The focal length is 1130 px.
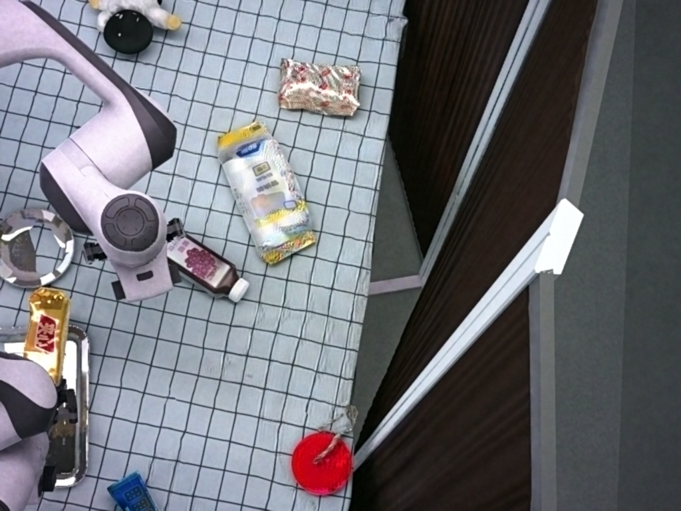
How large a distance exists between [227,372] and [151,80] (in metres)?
0.517

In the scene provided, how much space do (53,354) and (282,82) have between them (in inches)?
23.68

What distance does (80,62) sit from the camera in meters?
1.340

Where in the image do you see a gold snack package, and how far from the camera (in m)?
(40, 330), 1.650 m

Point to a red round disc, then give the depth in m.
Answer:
(313, 456), 1.723 m

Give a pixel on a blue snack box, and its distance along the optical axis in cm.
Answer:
[123,494], 166.2 cm

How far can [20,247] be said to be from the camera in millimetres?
1810

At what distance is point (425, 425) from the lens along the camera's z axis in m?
1.248

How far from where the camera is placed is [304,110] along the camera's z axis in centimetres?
191.1

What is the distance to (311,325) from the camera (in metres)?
1.799

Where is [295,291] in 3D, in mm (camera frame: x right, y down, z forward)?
(-72, 57, 1815)

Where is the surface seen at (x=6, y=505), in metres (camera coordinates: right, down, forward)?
(-0.394, 0.295, 1.333)

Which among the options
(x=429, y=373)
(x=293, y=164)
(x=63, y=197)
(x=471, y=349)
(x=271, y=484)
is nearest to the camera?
(x=471, y=349)

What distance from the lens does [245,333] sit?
1.790 metres

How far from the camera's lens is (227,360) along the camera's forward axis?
1774mm

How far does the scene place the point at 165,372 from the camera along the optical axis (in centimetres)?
176.4

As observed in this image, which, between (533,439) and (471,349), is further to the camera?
(471,349)

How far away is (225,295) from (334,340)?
18.7 cm

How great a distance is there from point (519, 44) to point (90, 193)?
589 mm

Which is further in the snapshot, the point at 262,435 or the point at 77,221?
the point at 262,435

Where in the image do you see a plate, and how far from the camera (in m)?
(16,243), 1.811 m
